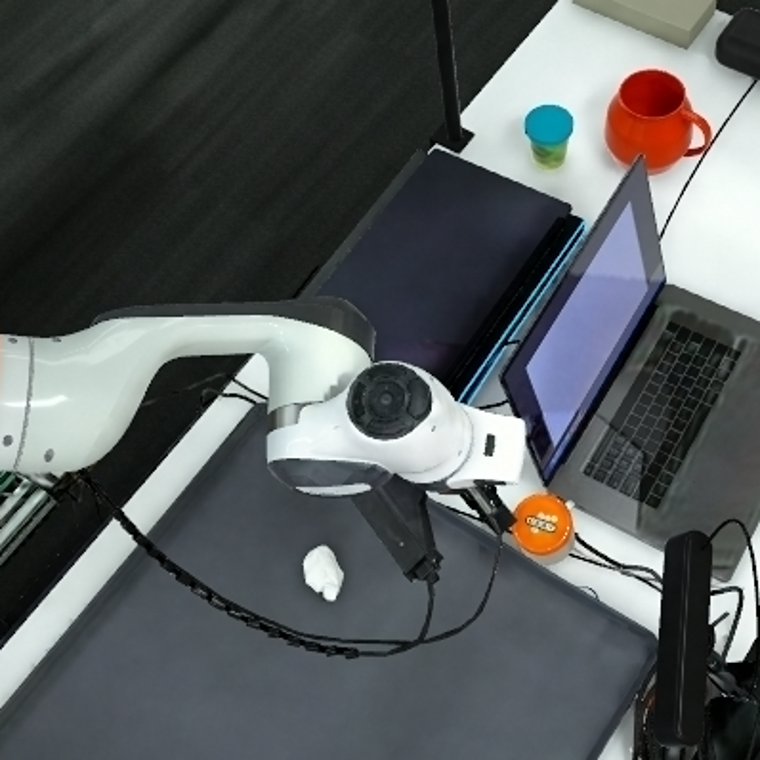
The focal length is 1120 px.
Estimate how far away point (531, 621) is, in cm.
134.5
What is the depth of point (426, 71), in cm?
283.8
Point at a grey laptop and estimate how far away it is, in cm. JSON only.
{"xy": [634, 447], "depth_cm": 143.9}
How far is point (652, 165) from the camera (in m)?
1.626
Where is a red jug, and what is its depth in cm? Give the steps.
Location: (657, 130)
Opposite edges: (628, 76), (673, 166)
Size in the image = sqrt((673 - 628)^2 + (166 - 76)^2) = 101 px
Physical size: about 14.4 cm
Distance from the camera = focal length * physical size / size in the image = 1120 * 14.4 / 101 = 159.7 cm
